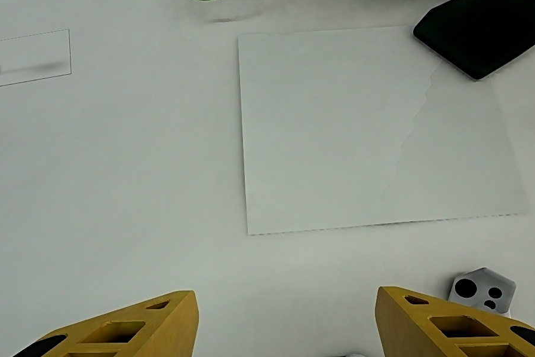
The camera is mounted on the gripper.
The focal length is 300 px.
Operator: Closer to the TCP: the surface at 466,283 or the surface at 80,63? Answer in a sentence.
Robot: Of the surface at 466,283 and the surface at 80,63, the one closer to the gripper's fingertips is the surface at 466,283.
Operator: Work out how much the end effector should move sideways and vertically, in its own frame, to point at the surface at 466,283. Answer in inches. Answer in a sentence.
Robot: It's 6.4 in right and 4.4 in down in the gripper's frame.
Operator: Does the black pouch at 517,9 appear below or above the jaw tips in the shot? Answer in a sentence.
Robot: The black pouch at 517,9 appears above the jaw tips in the shot.
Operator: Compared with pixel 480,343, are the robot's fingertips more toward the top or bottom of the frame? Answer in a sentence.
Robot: The robot's fingertips are closer to the top edge than pixel 480,343.
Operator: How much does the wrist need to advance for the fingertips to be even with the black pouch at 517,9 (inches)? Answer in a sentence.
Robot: The axial distance from the jaws to the black pouch at 517,9 is 12.5 in.
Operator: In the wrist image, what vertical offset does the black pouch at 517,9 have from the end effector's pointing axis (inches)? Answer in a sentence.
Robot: According to the wrist camera, the black pouch at 517,9 sits relative to the claw's center line at 4.2 in up.
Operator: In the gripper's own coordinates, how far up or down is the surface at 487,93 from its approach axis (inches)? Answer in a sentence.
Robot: Seen from the wrist camera, the surface at 487,93 sits off the gripper axis vertically, at 0.9 in up.
